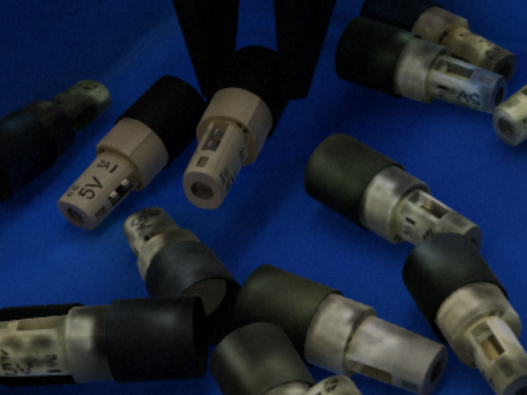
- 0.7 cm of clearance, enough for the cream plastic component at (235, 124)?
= No
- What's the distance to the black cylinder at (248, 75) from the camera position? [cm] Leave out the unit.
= 41.5
